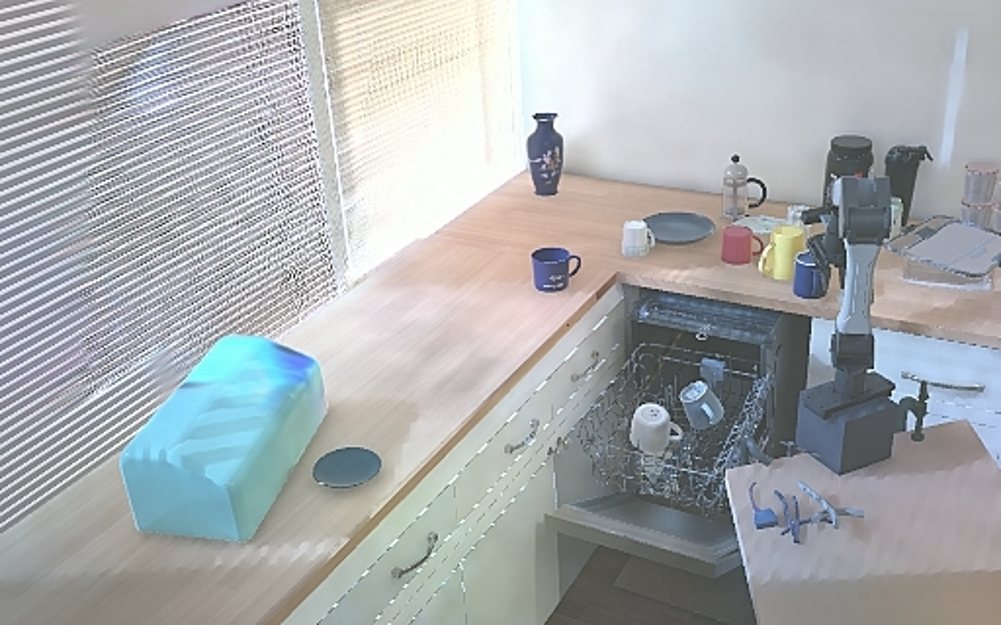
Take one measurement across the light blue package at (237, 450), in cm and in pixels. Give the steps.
Physical size ≈ 27.5 cm
Edges: (162, 405), (287, 480)
Apparent size = sqrt((287 - 162)^2 + (480 - 405)^2) = 146 px
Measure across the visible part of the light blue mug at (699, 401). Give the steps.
Physical size ≈ 11.5 cm
Edges: (691, 385), (712, 425)
Apparent size = sqrt((712 - 691)^2 + (425 - 385)^2) = 45 px
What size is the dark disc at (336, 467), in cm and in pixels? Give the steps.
Physical size ≈ 13.6 cm
Edges: (312, 467), (381, 467)
Apparent size = 381 - 312 = 69 px
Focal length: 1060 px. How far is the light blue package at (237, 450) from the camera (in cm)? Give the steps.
Distance from the camera = focal length * physical size / apparent size = 1060 * 27.5 / 146 = 199.7 cm
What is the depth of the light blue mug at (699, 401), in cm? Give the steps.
Distance from the camera = focal length * physical size / apparent size = 1060 * 11.5 / 45 = 270.9 cm
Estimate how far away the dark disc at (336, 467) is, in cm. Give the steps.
Distance from the camera = focal length * physical size / apparent size = 1060 * 13.6 / 69 = 208.9 cm
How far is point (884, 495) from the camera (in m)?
2.154
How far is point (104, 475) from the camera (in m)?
2.134
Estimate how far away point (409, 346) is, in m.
2.542
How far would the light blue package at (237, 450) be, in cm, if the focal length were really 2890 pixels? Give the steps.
Distance from the camera = focal length * physical size / apparent size = 2890 * 27.5 / 146 = 544.3 cm
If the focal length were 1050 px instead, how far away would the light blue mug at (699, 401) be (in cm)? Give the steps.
Distance from the camera = focal length * physical size / apparent size = 1050 * 11.5 / 45 = 268.3 cm
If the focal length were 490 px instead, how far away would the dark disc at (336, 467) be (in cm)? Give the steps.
Distance from the camera = focal length * physical size / apparent size = 490 * 13.6 / 69 = 96.6 cm
